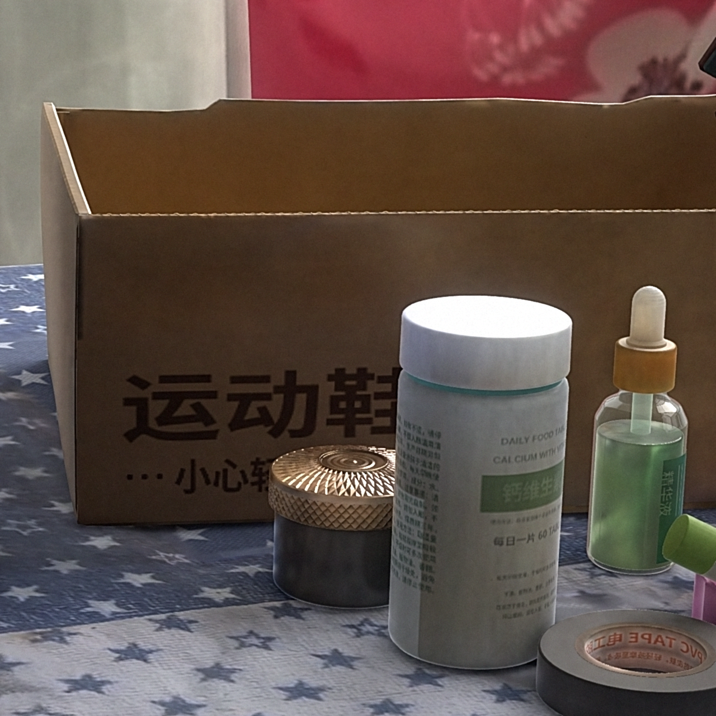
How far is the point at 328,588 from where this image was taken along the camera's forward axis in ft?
2.510

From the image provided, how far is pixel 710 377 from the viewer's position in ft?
2.805

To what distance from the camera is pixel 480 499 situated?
707mm

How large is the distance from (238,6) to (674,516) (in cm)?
114.5

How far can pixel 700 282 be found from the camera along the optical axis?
844 millimetres

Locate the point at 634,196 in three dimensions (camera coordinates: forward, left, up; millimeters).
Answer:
(1048, -116, 68)

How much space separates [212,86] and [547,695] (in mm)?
1217

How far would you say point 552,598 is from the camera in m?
0.731

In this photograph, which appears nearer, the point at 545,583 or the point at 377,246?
the point at 545,583

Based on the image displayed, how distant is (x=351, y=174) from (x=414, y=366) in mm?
325

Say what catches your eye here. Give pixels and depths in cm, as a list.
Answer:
- white bottle (448, 590): 71.6 cm

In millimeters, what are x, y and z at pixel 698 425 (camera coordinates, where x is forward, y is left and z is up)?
(860, -118, -23)

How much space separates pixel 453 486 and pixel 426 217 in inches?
5.53

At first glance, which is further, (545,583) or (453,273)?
(453,273)

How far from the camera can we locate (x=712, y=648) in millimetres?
711

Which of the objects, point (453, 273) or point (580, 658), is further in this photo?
point (453, 273)

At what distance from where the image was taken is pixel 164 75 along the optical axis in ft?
5.997

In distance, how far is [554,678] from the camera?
695 mm
